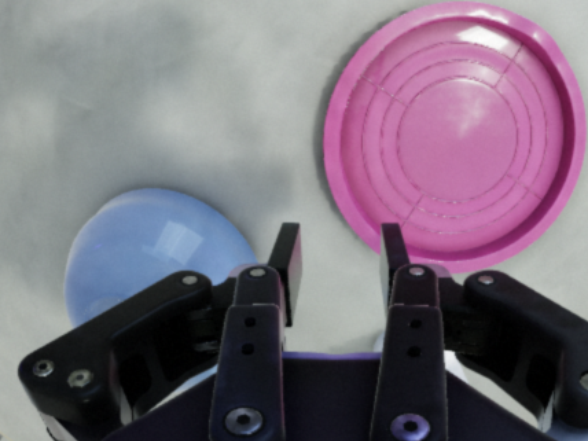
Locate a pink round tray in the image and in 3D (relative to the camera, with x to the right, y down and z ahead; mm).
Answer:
(448,111), at (97, -67, 245)

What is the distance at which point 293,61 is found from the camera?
24.4 centimetres

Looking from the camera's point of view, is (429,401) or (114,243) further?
(114,243)

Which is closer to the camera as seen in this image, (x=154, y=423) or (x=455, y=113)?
(x=154, y=423)

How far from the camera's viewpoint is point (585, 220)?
0.871 ft

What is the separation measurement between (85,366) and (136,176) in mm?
223

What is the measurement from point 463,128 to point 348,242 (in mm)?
109

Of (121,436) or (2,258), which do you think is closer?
(121,436)

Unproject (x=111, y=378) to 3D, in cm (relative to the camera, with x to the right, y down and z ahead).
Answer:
(-3.9, 3.4, 7.9)

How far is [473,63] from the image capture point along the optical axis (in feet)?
0.759

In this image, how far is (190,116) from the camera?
0.863ft

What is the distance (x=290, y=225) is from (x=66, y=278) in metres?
0.180

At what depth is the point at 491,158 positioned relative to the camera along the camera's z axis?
0.830 ft

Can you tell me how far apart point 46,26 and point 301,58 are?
0.634 ft

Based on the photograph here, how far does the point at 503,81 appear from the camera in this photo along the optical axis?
0.233 metres

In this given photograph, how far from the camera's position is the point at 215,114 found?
0.261 metres

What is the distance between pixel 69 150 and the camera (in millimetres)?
280

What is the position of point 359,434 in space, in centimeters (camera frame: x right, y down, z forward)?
(1.0, 3.7, 6.5)
